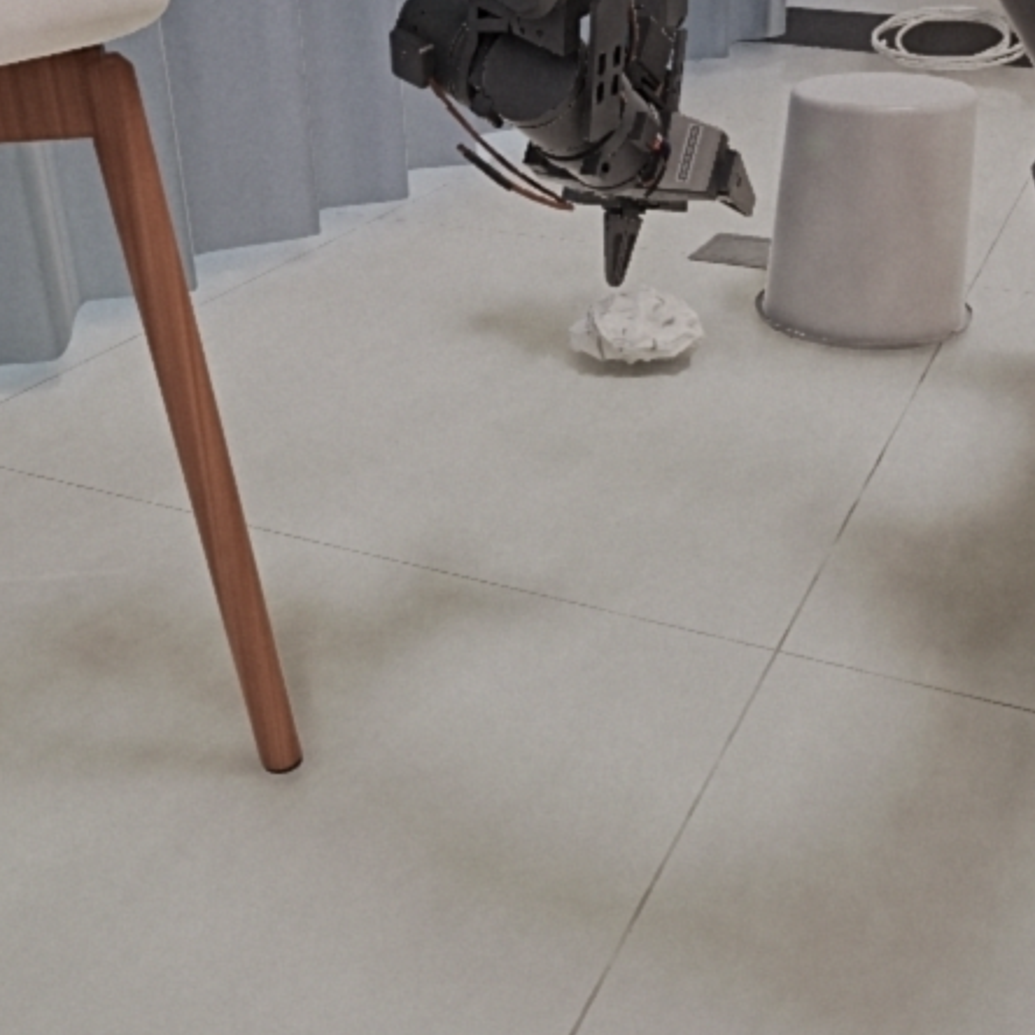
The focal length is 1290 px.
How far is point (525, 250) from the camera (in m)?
1.654
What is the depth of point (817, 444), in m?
1.128
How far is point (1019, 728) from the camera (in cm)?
77.4
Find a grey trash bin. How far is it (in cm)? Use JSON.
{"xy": [868, 222], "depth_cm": 127.5}
